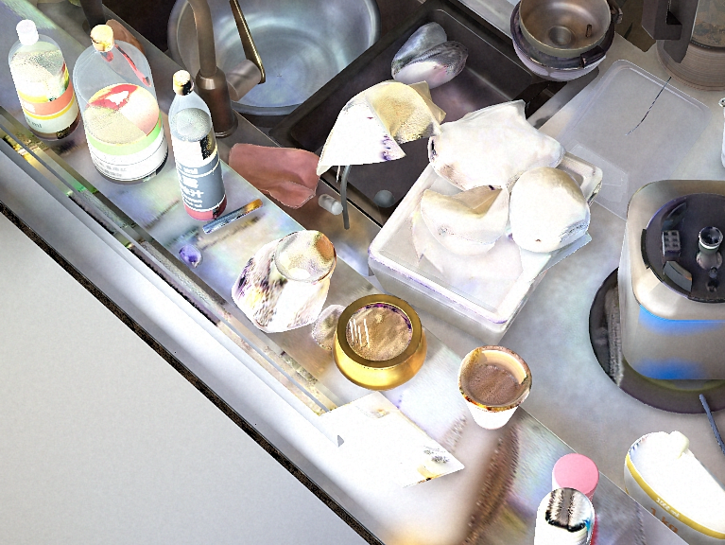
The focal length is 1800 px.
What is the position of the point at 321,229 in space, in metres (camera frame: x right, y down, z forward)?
(-0.056, -0.059, 2.488)

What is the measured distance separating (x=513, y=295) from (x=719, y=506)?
396 mm

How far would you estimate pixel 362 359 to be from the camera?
2162 millimetres

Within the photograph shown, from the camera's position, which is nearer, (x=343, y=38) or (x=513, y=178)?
(x=513, y=178)

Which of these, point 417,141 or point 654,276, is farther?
point 417,141

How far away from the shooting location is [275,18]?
294.2 centimetres

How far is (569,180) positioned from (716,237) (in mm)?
231

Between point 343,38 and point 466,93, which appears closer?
point 466,93

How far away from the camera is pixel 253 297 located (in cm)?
222.0

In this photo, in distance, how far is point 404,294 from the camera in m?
2.392

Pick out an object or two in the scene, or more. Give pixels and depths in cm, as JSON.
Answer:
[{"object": "cream hanging cloth", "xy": [380, 134], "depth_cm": 229.4}, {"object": "large bottle", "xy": [119, 112], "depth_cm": 225.0}, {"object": "slim sauce bottle", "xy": [196, 137], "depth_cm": 219.8}]

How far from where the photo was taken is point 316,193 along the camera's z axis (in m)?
2.520

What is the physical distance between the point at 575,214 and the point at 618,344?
193 millimetres

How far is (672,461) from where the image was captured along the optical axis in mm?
2083

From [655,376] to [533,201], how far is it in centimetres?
27.4

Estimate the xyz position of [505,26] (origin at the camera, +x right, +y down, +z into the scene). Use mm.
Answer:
(211, -363, 2664)

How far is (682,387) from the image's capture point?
7.652ft

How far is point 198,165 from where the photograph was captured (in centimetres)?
224.4
